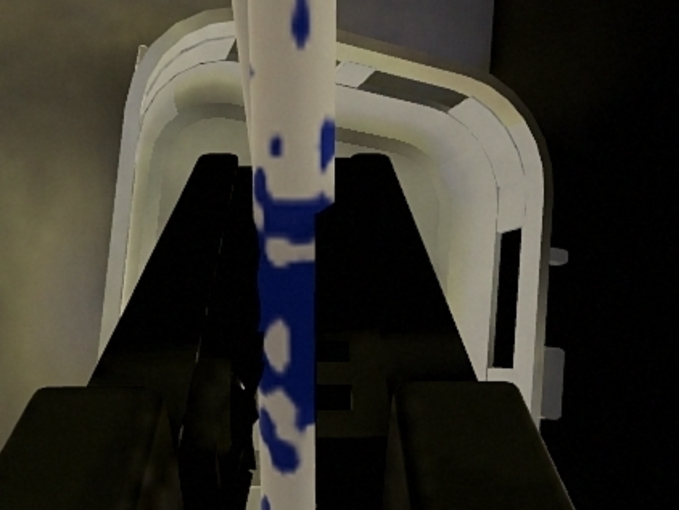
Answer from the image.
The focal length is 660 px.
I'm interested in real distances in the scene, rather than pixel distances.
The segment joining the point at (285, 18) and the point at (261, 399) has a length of 0.032 metres.
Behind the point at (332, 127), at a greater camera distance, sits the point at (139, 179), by 0.112 metres.
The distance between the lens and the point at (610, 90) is 0.167 metres.
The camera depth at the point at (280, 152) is 0.053 metres.
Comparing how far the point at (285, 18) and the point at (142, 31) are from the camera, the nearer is the point at (285, 18).
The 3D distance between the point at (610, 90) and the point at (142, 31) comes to 0.122 metres.
